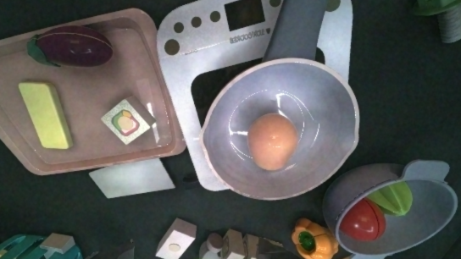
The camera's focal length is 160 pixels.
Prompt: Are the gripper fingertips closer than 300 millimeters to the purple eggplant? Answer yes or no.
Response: yes

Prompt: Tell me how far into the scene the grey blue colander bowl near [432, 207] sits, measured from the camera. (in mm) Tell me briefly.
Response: The depth is 187 millimeters.

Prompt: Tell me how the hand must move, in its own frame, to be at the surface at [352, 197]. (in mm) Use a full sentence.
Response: The gripper should go 157 millimeters right, 23 millimeters down and 83 millimeters forward.

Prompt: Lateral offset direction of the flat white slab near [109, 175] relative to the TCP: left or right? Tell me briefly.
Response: That's left.

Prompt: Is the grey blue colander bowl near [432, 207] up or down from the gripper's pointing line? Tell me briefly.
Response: It's down in the gripper's frame.

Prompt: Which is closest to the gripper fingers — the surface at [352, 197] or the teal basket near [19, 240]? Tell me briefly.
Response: It would be the surface at [352, 197].

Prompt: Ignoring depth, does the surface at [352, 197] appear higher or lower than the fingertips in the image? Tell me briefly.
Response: In the image, the surface at [352, 197] appears higher than the fingertips.

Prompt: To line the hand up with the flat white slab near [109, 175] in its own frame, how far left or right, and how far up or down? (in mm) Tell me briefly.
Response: Go 130 millimeters left and 21 millimeters down.

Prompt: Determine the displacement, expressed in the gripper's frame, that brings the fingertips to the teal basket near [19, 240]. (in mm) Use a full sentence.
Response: It's 326 millimeters left, 159 millimeters down and 178 millimeters forward in the gripper's frame.

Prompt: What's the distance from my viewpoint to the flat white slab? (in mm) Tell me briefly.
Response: Maybe 221 millimeters.

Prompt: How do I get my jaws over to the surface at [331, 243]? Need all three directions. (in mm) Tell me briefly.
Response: It's 168 millimeters right, 107 millimeters down and 116 millimeters forward.

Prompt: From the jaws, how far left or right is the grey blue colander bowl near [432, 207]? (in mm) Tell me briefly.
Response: Best guess: 265 millimeters right.

